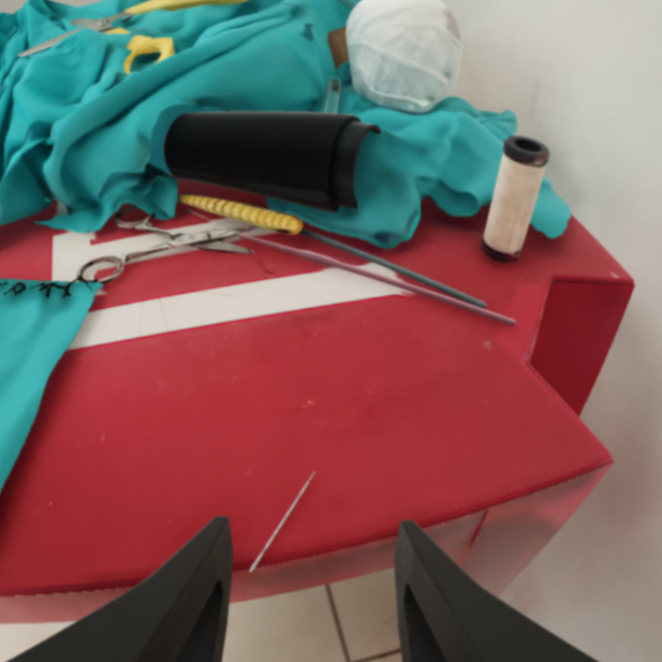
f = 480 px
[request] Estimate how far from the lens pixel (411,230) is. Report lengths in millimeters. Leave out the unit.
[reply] 220
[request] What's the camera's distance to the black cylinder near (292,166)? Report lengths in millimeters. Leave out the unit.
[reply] 203
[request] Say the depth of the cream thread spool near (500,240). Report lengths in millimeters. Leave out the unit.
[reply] 209
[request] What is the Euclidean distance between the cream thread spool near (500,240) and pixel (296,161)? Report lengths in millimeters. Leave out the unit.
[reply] 98
